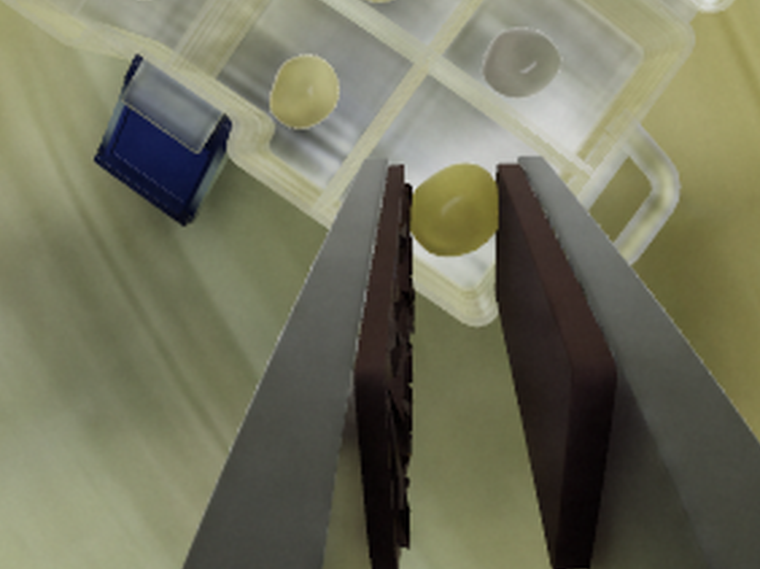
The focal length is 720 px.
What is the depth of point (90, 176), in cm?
13.7
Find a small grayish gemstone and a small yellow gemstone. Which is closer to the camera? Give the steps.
Small grayish gemstone: at (529, 60), depth ≈ 12.4 cm
Small yellow gemstone: at (443, 206), depth ≈ 9.1 cm
Compare the depths: 9.1 < 12.4
Closer: small yellow gemstone
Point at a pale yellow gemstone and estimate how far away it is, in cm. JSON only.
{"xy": [295, 93], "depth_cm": 12.6}
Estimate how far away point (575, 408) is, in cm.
4.7
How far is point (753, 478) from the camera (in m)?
0.035
